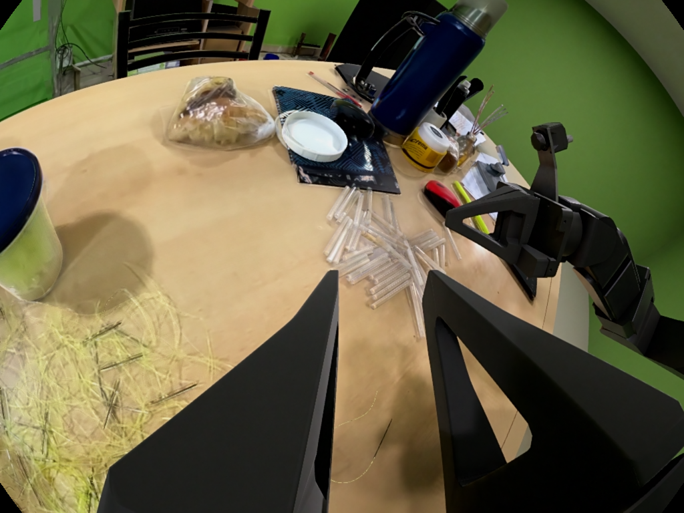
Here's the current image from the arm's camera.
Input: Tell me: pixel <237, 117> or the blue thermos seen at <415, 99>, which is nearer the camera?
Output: Pixel <237, 117>
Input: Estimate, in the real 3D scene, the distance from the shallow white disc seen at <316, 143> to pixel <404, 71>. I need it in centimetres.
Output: About 20.6 cm
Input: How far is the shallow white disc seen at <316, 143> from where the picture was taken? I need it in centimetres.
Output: About 39.4 cm
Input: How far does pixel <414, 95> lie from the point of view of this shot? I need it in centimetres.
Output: About 41.6 cm
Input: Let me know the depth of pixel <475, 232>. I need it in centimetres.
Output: About 23.4 cm
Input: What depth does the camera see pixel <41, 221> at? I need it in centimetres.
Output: About 12.7 cm
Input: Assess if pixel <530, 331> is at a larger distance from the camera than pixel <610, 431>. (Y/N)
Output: Y
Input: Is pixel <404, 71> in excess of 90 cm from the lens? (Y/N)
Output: N
